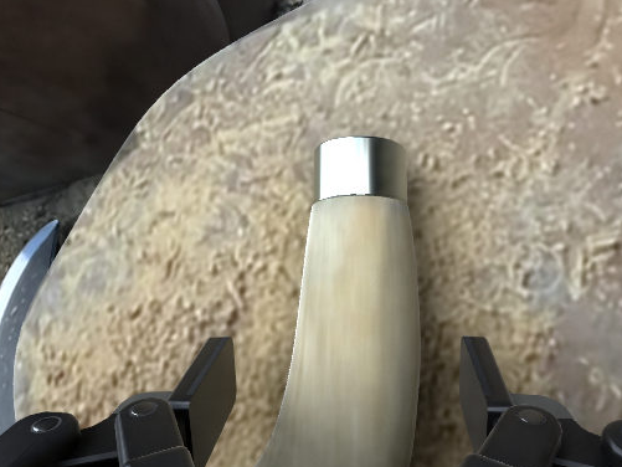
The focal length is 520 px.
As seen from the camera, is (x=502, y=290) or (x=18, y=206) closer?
(x=502, y=290)

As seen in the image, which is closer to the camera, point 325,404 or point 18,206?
point 325,404

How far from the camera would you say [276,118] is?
0.634 ft

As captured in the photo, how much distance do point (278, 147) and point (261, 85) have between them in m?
0.025

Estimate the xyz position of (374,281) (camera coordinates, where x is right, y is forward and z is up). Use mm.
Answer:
(18, 147, -13)

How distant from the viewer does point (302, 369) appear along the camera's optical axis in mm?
149

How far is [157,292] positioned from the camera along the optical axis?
191mm

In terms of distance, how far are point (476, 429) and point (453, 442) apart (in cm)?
4.4

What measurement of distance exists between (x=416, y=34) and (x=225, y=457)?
6.44 inches

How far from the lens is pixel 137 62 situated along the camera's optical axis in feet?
1.049

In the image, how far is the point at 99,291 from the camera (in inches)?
7.73

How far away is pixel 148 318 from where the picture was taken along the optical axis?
190mm

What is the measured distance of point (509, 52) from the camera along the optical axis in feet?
0.604

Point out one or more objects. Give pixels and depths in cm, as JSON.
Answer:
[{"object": "pale wooden knife handle", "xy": [349, 327], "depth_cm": 14.5}]

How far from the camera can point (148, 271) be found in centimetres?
19.3

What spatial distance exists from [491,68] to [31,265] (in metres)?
0.362

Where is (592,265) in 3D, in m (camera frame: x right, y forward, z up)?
(0.095, 0.170, -0.011)

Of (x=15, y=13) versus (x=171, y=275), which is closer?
(x=171, y=275)
